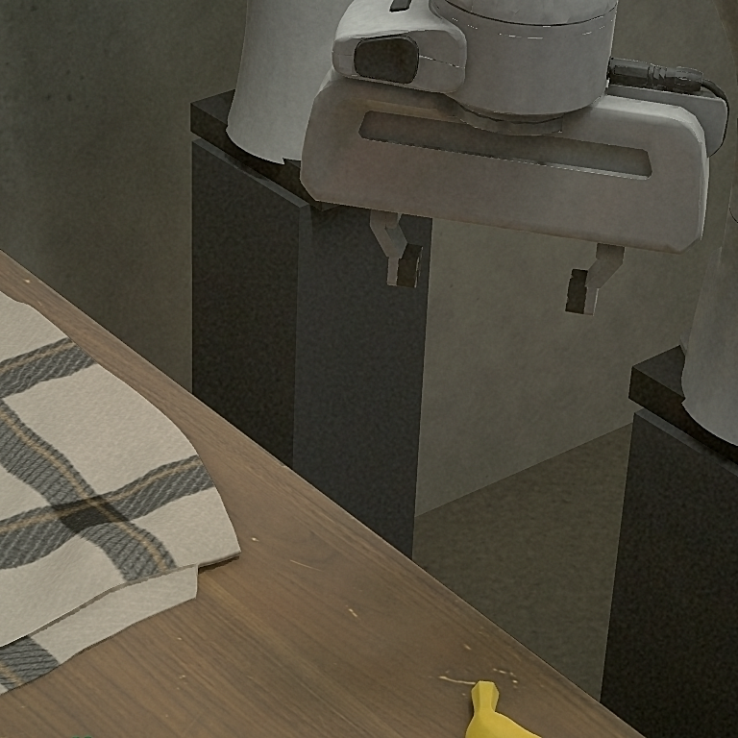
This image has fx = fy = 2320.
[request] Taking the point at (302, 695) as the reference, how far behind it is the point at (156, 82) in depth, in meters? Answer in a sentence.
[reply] The point at (156, 82) is 1.09 m farther back.
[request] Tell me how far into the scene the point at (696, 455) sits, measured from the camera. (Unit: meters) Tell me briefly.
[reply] About 1.52 m from the camera.
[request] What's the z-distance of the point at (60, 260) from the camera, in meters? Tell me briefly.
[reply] Looks like 2.40 m.
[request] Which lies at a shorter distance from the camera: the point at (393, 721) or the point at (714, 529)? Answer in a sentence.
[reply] It looks like the point at (393, 721) is nearer.
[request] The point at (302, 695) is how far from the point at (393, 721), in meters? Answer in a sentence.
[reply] They're about 0.05 m apart.
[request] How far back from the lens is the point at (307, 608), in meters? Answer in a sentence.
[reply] It's 1.36 m away.
